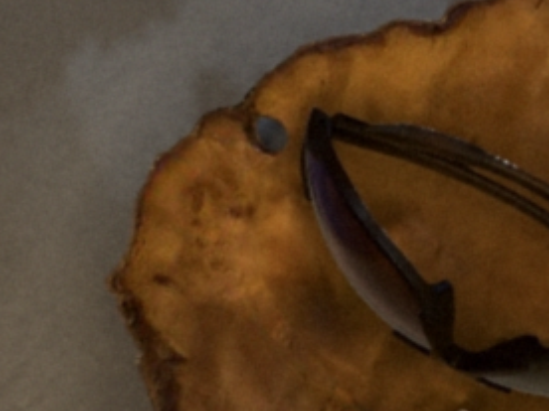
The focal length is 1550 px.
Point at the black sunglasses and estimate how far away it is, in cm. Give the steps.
Position in the image: (400, 288)
Endpoints: (449, 367), (546, 182)
Span in pixels = √((546 - 449)² + (367 - 182)²) = 209 px
Physical span ≈ 5.9 cm
Depth = focal length · physical span / span in pixels = 1550 · 5.9 / 209 = 43.8 cm
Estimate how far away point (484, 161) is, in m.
0.433
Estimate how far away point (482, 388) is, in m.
0.452
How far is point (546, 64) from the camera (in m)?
0.457
